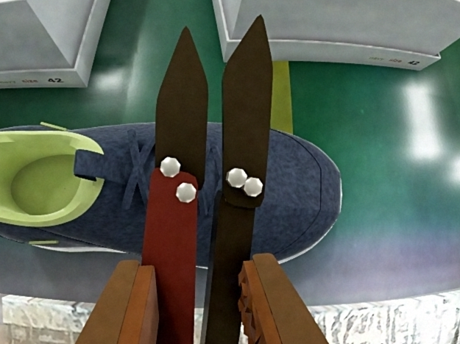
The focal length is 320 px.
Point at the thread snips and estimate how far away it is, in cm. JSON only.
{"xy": [241, 140], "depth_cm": 6.4}
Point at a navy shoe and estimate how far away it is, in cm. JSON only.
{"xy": [38, 168], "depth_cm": 21.1}
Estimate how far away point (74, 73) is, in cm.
22.3
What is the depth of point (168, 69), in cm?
6.3
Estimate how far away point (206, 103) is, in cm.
6.5
